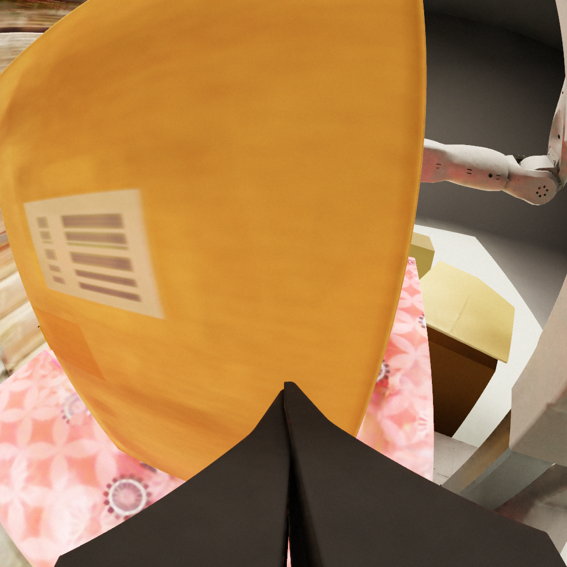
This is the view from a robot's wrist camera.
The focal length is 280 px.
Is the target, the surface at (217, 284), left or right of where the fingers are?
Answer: My answer: left.
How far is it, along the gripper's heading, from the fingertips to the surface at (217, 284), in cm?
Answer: Estimated 2.0 centimeters.
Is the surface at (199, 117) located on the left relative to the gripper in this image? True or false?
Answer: True
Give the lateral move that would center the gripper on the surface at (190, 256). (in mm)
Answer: Around 32 millimeters to the left.
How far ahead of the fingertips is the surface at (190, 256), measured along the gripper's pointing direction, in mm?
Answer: 20 millimeters in the pointing direction.
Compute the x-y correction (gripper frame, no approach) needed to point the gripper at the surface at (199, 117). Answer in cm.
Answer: Go 2.5 centimeters to the left and 8.4 centimeters up.
